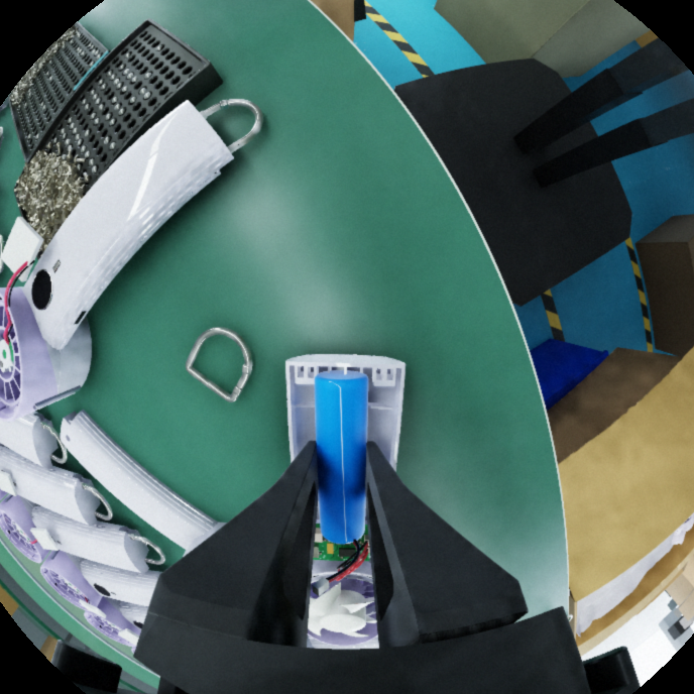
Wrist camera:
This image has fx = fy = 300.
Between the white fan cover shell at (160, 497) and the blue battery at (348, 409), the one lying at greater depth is the white fan cover shell.
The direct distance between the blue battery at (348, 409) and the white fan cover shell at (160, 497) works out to 0.135 metres.
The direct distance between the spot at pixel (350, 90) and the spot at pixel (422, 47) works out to 1.138 metres.
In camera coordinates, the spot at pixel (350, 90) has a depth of 0.099 metres.
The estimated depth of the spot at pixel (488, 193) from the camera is 0.562 metres.
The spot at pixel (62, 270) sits 0.082 metres from the camera.
